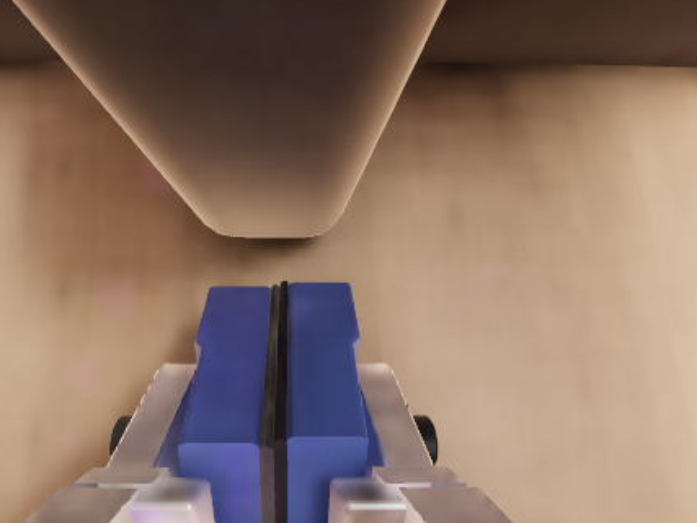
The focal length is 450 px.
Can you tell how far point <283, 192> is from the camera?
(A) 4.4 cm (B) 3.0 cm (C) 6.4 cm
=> C
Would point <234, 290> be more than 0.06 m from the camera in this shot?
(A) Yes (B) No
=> A
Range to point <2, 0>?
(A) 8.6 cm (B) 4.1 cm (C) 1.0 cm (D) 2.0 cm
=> A
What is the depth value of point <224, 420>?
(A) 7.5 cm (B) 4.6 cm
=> B
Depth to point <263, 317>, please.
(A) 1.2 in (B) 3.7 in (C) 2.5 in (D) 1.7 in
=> C
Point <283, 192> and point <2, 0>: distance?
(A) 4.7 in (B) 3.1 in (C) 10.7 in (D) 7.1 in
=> B
